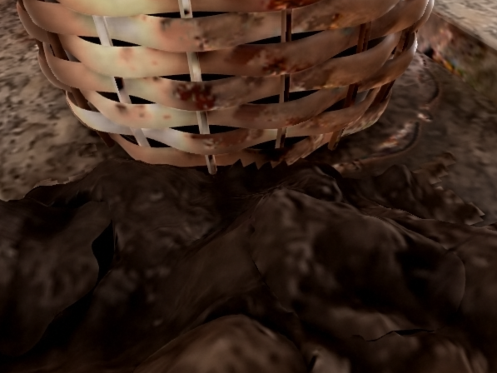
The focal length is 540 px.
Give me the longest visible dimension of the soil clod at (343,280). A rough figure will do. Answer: 4 cm
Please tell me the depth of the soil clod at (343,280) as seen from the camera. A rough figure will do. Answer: 11 cm
